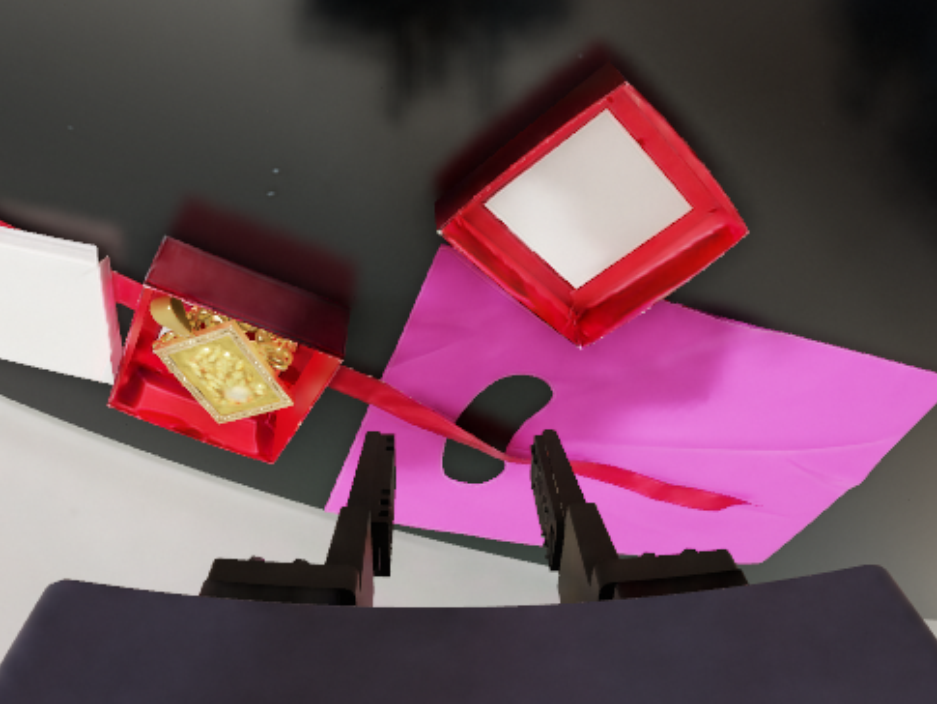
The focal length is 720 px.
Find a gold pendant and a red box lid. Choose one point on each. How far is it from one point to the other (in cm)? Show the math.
Gold pendant: pixel (211, 351), depth ≈ 26.6 cm
Red box lid: pixel (522, 215), depth ≈ 25.2 cm
Offset across the image ≈ 12.7 cm
Depth offset = 26.6 - 25.2 = 1.4 cm
Distance = √(offset across the image² + depth offset²) = √(12.7² + 1.4²) = 12.8 cm
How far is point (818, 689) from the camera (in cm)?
7.7
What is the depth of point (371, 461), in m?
0.166
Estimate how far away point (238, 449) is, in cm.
29.4
